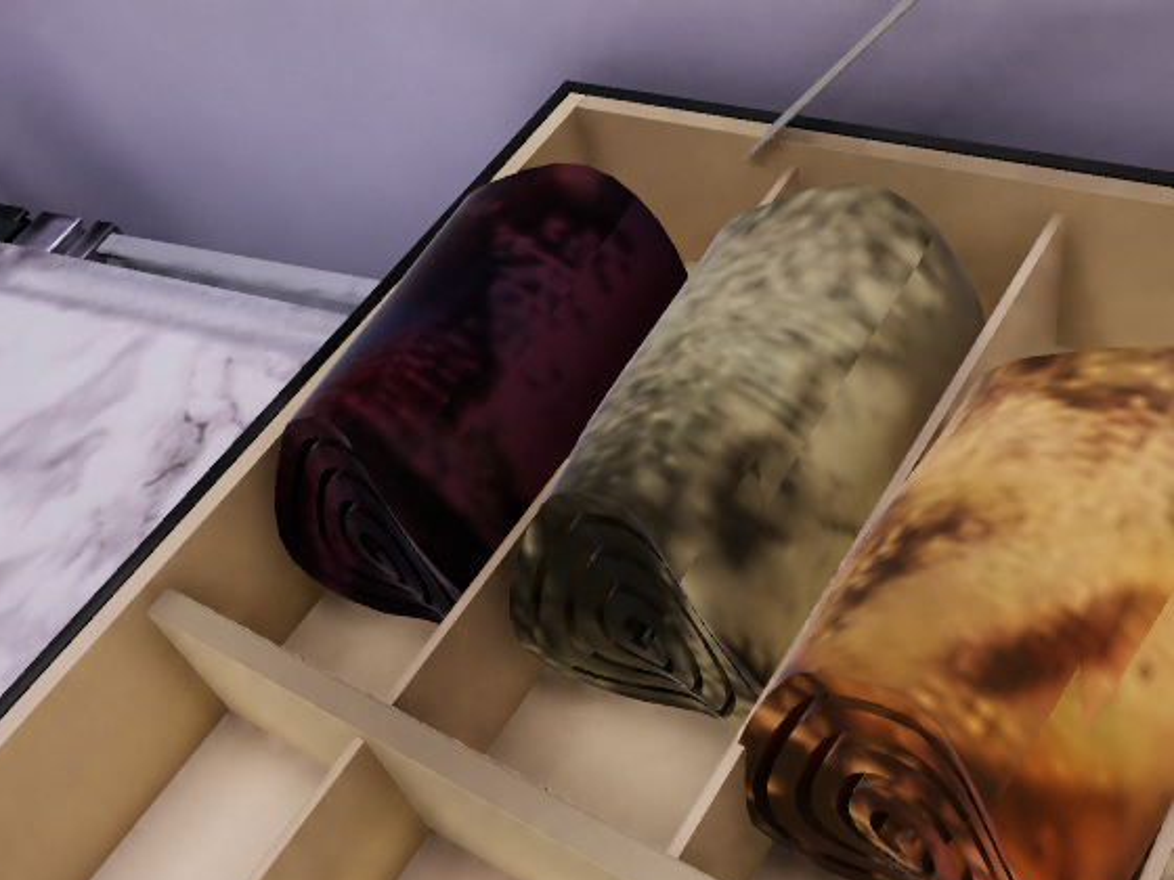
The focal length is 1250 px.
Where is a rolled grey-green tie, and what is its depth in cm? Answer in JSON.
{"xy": [829, 380], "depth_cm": 21.4}
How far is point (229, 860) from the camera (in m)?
0.252
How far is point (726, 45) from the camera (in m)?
0.296
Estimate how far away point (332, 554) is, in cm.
26.8
